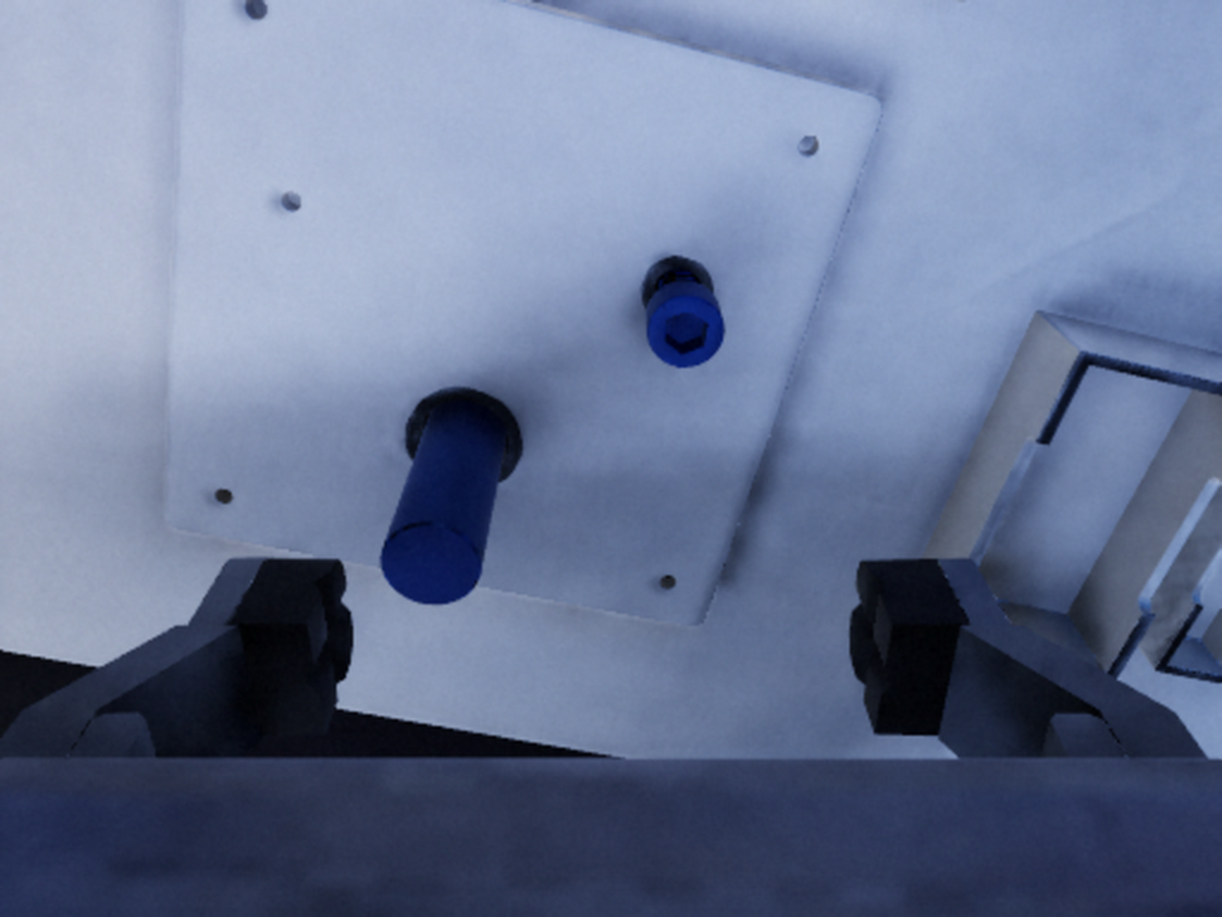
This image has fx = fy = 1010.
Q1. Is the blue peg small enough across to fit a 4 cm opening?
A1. yes

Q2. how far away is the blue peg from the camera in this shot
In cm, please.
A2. 15.5 cm

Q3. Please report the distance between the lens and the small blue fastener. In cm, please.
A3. 16.8 cm

